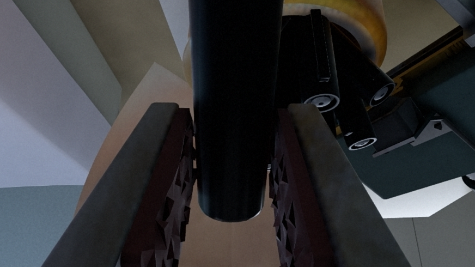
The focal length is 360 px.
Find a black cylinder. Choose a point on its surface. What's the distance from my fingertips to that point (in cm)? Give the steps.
Where the fingertips would meet: at (232, 146), depth: about 7.2 cm
Black cylinder: at (244, 15), depth: about 5.1 cm
Forward = object depth - fingertip depth = 5.1 - 7.2 = -2.1 cm
Right of the fingertips: about 0.2 cm
Down from the fingertips: about -1.7 cm
Distance = sqrt(forward^2 + right^2 + down^2) = sqrt((-2.1)^2 + 0.2^2 + (-1.7)^2) = 2.7 cm
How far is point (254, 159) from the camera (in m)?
0.065
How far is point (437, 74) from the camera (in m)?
0.203
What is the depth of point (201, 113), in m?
0.061
